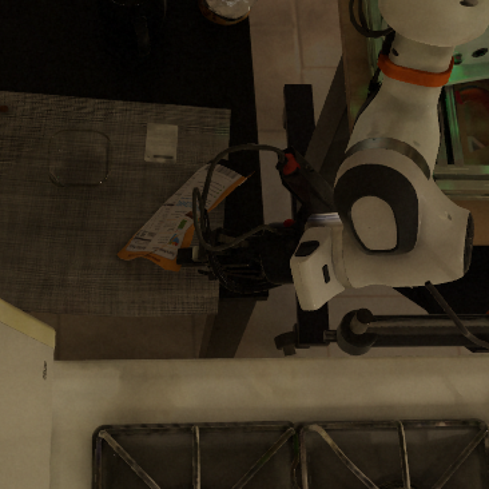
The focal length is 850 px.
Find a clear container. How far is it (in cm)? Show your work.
Position in the image: (70, 148)
Edge pixels: (47, 158), (113, 158)
Span in the image = 113 - 47 = 66 px
Actual span ≈ 9.2 cm
Depth = focal length × actual span / span in the image = 850 × 9.2 / 66 = 118.5 cm
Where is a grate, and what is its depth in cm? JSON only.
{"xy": [195, 434], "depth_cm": 89.9}
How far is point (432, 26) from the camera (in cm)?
70.0
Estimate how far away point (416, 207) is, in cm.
84.5
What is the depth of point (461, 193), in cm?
121.6
